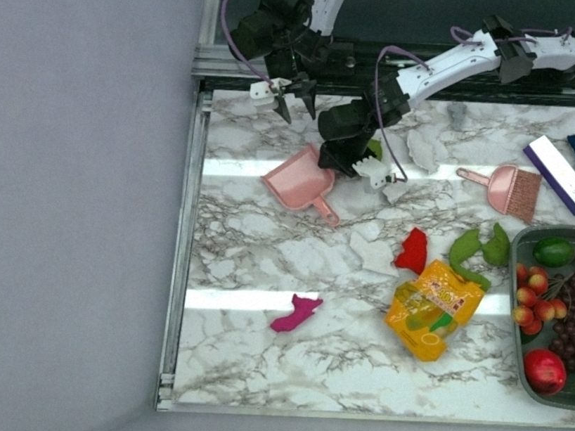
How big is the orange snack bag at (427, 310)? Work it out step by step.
Physical size ≈ 17.8 cm
Opposite edges: (402, 341), (457, 273)
Size in pixels = √((457 − 402)² + (341 − 273)²) = 87 px
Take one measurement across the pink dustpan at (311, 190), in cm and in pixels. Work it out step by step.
Physical size ≈ 13.1 cm
Opposite edges: (288, 208), (334, 173)
Size in pixels = √((334 − 288)² + (208 − 173)²) = 58 px
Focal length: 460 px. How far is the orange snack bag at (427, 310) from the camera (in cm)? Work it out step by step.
Depth = focal length × physical size / size in pixels = 460 × 17.8 / 87 = 94.1 cm
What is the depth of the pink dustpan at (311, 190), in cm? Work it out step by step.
Depth = focal length × physical size / size in pixels = 460 × 13.1 / 58 = 103.9 cm
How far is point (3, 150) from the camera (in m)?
0.504
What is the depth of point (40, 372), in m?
0.584
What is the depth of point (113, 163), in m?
0.752
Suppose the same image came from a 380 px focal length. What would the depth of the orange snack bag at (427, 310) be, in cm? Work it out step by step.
Depth = focal length × physical size / size in pixels = 380 × 17.8 / 87 = 77.7 cm
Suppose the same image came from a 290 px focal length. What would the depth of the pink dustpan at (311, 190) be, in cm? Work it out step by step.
Depth = focal length × physical size / size in pixels = 290 × 13.1 / 58 = 65.5 cm
